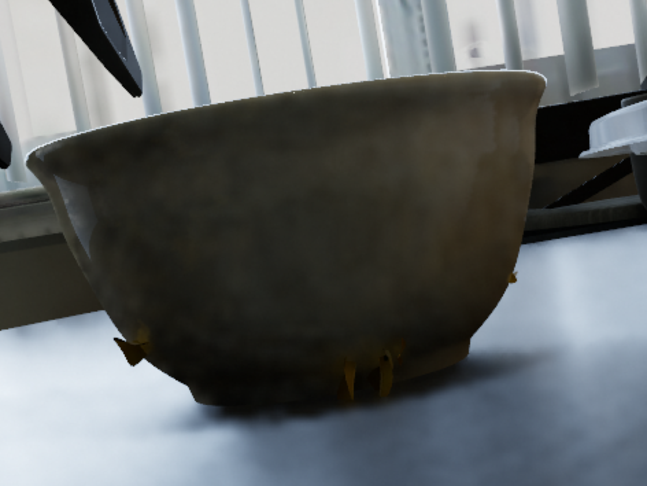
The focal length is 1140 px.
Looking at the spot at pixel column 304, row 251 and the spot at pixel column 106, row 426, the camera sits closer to the spot at pixel column 304, row 251.
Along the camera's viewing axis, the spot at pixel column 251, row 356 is 31 cm out.
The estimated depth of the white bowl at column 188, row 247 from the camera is 30 cm.
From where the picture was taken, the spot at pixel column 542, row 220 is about 98 cm away.
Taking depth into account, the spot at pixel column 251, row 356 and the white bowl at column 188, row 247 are 4 cm apart.
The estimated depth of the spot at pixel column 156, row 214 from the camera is 30 cm.
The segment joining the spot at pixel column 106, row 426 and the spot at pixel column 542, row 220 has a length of 69 cm.
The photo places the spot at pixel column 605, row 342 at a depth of 34 cm.
